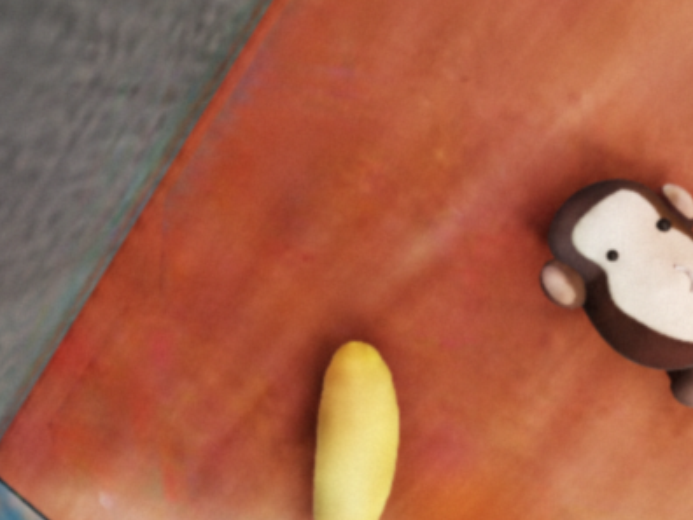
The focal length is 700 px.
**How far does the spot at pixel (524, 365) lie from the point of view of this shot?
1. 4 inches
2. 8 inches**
2

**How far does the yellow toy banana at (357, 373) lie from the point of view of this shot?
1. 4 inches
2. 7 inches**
2

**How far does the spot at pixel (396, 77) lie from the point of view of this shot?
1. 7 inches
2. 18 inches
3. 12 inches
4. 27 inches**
1

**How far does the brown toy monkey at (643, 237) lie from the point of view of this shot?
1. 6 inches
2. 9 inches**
1

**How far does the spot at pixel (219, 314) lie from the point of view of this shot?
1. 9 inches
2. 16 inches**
1

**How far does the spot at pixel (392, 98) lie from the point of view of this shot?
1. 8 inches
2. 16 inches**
1

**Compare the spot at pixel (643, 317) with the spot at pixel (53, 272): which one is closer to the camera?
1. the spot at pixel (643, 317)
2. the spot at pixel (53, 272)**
1

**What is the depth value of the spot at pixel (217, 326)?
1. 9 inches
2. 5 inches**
1

